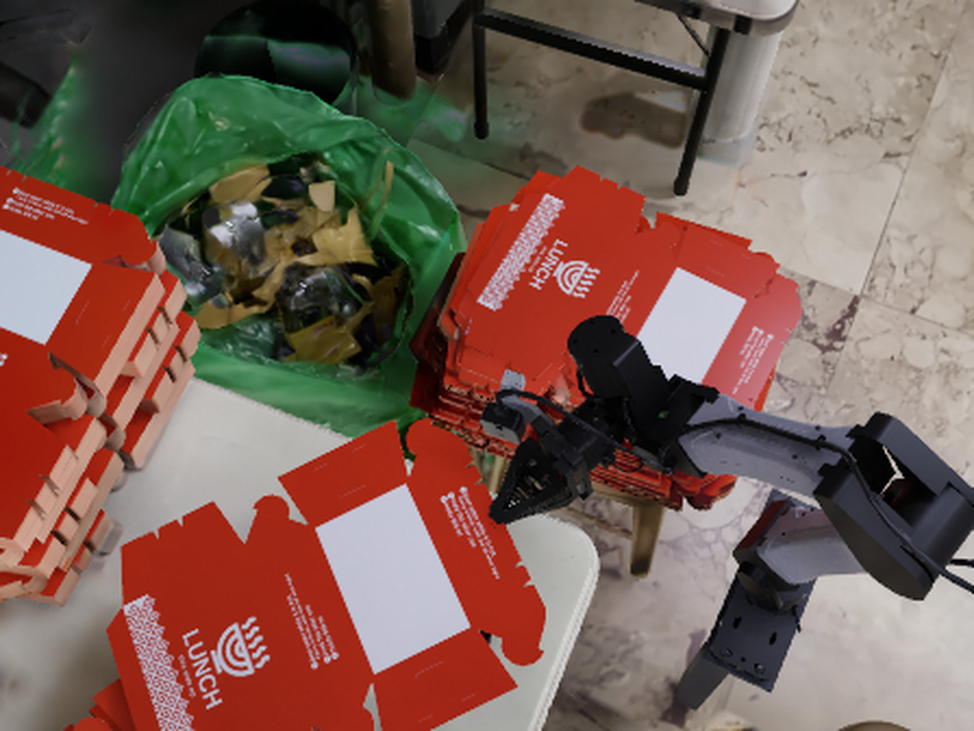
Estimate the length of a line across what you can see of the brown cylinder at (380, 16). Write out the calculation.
Actual size ~ 8.7 cm
Edges: (363, 18), (410, 13)
Apparent size = sqrt((410 - 363)**2 + (18 - 13)**2) = 47 px
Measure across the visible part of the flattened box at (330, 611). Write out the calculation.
Actual size ~ 40.8 cm
Edges: (128, 702), (508, 533)
Apparent size = sqrt((508 - 128)**2 + (702 - 533)**2) = 416 px
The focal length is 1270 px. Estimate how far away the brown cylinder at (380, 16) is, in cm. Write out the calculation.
Distance from the camera = focal length * actual size / apparent size = 1270 * 8.7 / 47 = 235.1 cm
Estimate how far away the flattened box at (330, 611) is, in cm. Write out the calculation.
Distance from the camera = focal length * actual size / apparent size = 1270 * 40.8 / 416 = 124.6 cm
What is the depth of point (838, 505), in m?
0.993
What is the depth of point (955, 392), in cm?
223.4
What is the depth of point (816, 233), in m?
2.376
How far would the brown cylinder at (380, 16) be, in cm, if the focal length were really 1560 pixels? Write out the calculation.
Distance from the camera = focal length * actual size / apparent size = 1560 * 8.7 / 47 = 288.8 cm
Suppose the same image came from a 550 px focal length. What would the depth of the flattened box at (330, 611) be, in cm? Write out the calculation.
Distance from the camera = focal length * actual size / apparent size = 550 * 40.8 / 416 = 53.9 cm
